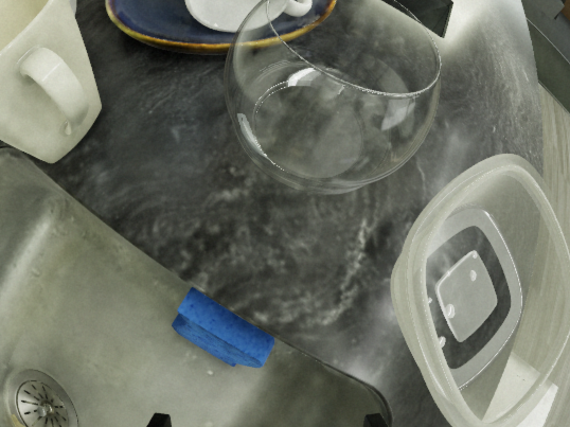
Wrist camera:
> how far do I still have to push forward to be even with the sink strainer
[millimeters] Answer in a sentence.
That'd be 132 mm.
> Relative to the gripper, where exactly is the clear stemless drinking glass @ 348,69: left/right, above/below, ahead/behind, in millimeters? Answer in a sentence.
Travel 62 mm to the right, 213 mm up and 77 mm forward.
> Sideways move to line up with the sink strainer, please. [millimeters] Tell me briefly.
278 mm to the left, roughly.
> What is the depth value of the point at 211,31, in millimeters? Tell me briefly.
Roughly 218 mm from the viewpoint.
